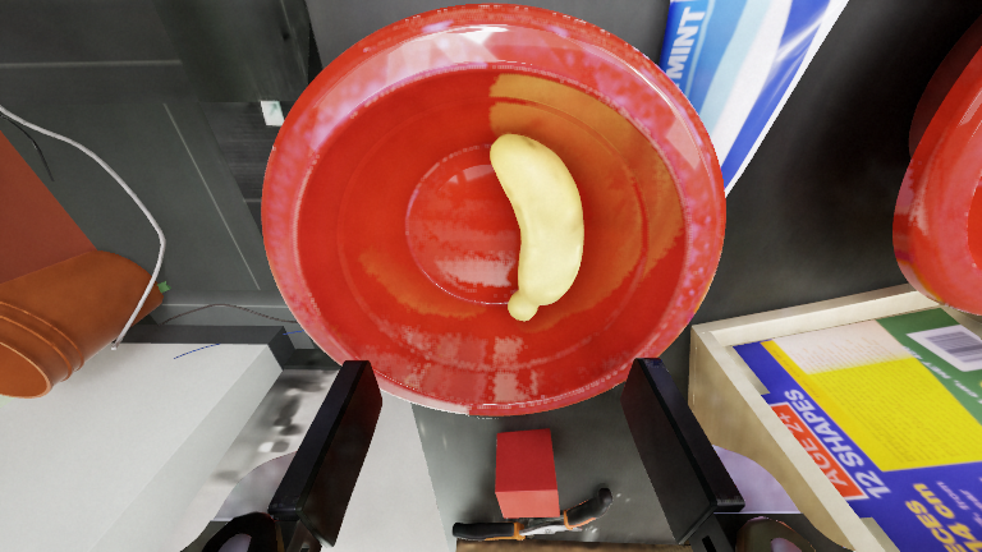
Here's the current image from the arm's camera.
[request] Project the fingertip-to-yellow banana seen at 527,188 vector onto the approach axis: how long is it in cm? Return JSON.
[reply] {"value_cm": 5.4}
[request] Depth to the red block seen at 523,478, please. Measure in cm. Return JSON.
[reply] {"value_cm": 23.7}
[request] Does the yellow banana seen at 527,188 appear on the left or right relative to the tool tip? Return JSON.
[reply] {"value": "right"}
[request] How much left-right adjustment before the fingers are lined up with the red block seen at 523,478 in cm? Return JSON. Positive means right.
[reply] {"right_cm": 2.2}
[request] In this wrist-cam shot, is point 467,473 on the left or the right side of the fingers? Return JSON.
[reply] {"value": "left"}
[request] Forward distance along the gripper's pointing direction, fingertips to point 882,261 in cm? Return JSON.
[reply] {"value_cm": 7.4}
